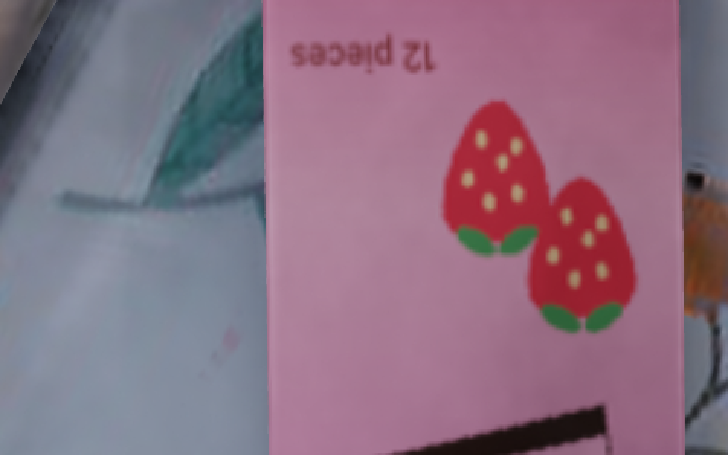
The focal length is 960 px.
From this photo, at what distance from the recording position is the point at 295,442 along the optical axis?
11.5 cm

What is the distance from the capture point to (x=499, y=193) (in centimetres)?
11.6

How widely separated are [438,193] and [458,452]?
1.23 inches

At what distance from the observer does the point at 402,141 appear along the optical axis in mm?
117

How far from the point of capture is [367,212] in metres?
0.117

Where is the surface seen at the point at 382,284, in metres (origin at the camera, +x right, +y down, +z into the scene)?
(0.002, 0.007, 0.116)

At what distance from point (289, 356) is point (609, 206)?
0.140 feet

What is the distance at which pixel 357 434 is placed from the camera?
115mm

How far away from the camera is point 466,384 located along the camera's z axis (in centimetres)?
11.4

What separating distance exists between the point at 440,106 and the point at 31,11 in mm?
74

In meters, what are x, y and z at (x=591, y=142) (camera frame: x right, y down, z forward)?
(0.027, -0.010, 0.115)

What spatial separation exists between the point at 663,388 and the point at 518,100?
3.9 cm

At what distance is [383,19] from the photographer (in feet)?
0.388

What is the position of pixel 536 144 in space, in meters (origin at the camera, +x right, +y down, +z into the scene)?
(0.021, -0.010, 0.116)

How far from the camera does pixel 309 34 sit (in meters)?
0.119

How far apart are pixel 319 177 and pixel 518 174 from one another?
0.079ft

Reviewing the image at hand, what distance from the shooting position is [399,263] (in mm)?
116
